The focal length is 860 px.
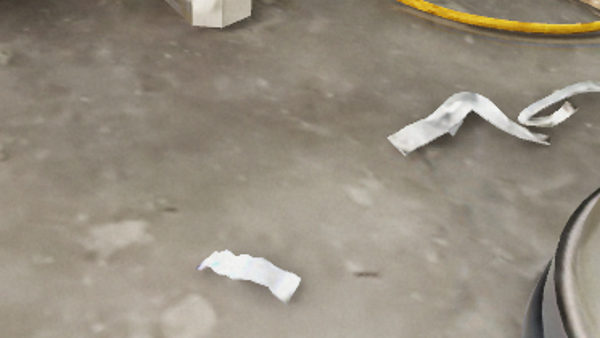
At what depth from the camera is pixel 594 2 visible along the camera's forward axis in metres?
0.481

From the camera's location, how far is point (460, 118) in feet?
1.240

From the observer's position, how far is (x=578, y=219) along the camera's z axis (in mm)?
283

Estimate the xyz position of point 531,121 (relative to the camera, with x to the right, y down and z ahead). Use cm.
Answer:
(10.4, -2.1, 38.7)

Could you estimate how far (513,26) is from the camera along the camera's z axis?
44.9 centimetres

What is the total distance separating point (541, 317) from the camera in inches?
11.07

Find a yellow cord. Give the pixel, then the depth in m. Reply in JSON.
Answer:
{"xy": [489, 21], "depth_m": 0.450}

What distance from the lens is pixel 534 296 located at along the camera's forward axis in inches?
11.46

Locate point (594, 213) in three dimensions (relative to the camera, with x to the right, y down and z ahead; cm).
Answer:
(9.3, 1.4, 26.9)

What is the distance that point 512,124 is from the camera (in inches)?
14.98

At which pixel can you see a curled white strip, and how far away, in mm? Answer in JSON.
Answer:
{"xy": [538, 107], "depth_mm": 399}

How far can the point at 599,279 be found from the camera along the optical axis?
24.6 centimetres
